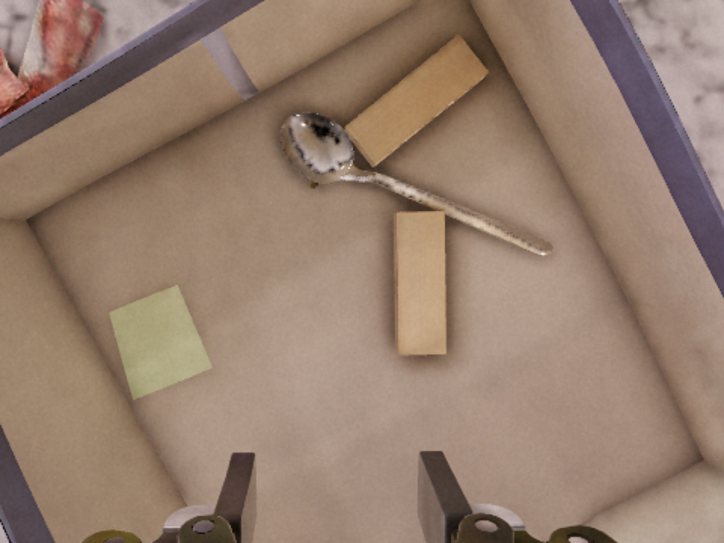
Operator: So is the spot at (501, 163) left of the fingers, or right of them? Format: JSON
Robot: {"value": "right"}
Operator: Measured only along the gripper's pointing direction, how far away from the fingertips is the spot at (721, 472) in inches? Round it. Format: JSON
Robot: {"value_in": 5}
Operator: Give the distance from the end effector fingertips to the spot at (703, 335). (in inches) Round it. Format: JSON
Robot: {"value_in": 8}
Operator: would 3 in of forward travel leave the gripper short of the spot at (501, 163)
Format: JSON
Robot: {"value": true}
